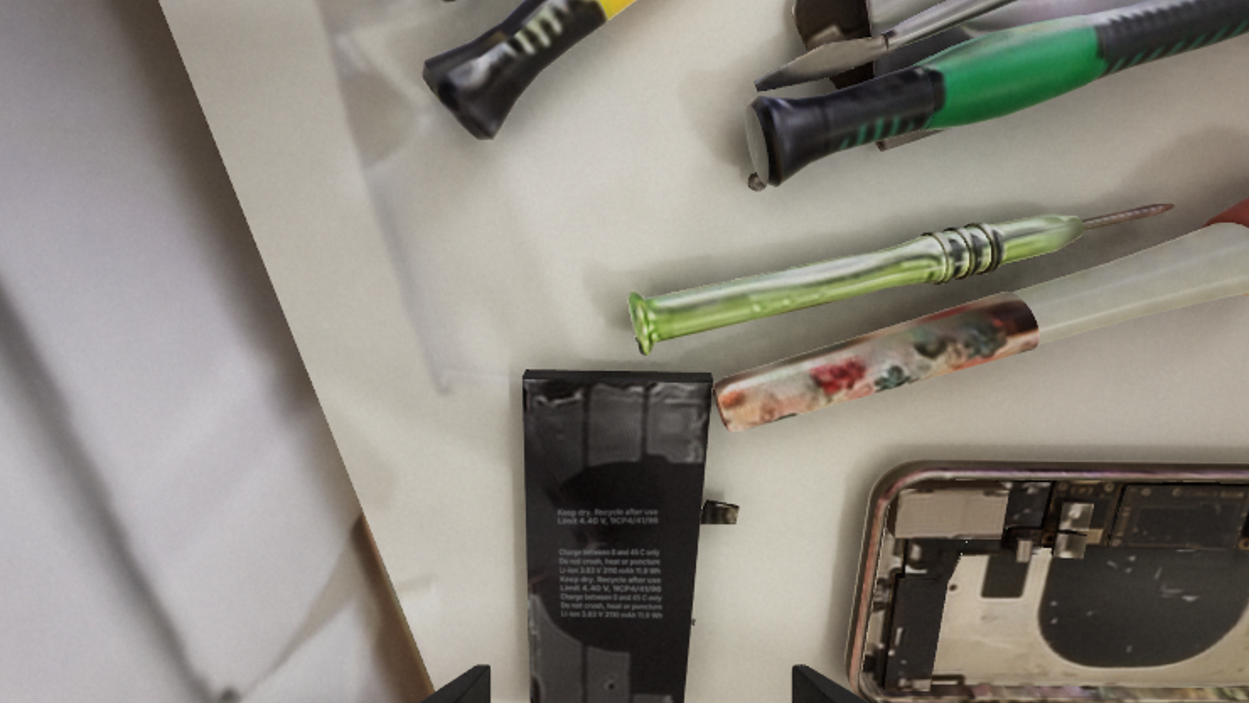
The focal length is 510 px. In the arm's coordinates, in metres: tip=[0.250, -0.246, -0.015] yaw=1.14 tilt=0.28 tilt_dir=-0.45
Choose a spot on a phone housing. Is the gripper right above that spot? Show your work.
Phone housing: pixel (1195, 627)
Going straight down, the gripper lands at: (638, 571)
Gap right in the picture ≈ 0.149 m
Gap up in the picture ≈ -0.021 m
Picture right, in the arm's axes = (cos(yaw), sin(yaw)) = (cos(1.14), sin(1.14)) = (0.418, 0.909)
Picture up, in the arm's axes = (-sin(yaw), cos(yaw)) = (-0.909, 0.418)
Move = gap right × picture right + gap up × picture up = 0.149 × (0.418, 0.909) + (-0.021) × (-0.909, 0.418) = (0.081, 0.127) m
Goal = tip + move = (0.250, -0.246) + (0.081, 0.127) = (0.331, -0.119) m
Length of the move = √(0.081² + 0.127²) = 0.151 m
Lined up (within 0.02 m)? 0.151 ≥ 0.02, so no
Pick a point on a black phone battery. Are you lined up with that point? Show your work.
Black phone battery: pixel (580, 427)
Going straight down, the gripper lands at: (638, 571)
Gap right in the picture ≈ -0.013 m
Gap up in the picture ≈ 0.040 m
Picture right, in the arm's axes = (cos(yaw), sin(yaw)) = (cos(1.14), sin(1.14)) = (0.418, 0.909)
Picture up, in the arm's axes = (-sin(yaw), cos(yaw)) = (-0.909, 0.418)
Move = gap right × picture right + gap up × picture up = -0.013 × (0.418, 0.909) + 0.040 × (-0.909, 0.418) = (-0.042, 0.005) m
Goal = tip + move = (0.250, -0.246) + (-0.042, 0.005) = (0.208, -0.241) m
Length of the move = √((-0.042)² + 0.005²) = 0.042 m
Lined up (within 0.02 m)? 0.042 ≥ 0.02, so no
